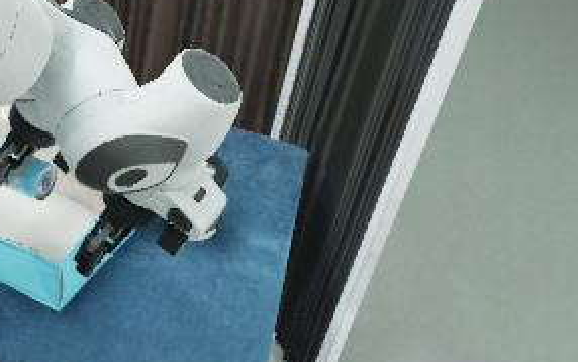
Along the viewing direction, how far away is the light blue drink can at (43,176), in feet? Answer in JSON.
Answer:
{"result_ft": 4.0}
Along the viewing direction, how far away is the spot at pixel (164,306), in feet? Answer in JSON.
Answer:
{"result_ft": 4.2}
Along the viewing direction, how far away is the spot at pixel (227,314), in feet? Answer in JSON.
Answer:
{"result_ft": 4.2}
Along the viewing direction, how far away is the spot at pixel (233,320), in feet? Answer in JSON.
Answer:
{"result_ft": 4.2}
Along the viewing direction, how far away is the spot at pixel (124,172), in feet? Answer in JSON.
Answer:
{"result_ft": 2.7}
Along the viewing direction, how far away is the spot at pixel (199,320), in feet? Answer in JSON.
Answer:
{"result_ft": 4.2}
